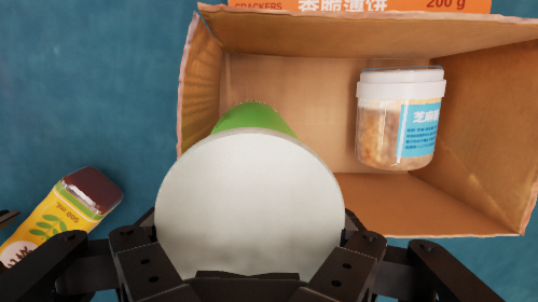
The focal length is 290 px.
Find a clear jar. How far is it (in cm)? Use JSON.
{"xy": [394, 124], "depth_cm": 25.3}
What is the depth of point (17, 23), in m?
0.299
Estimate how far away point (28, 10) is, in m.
0.296
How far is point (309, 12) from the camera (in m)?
0.166
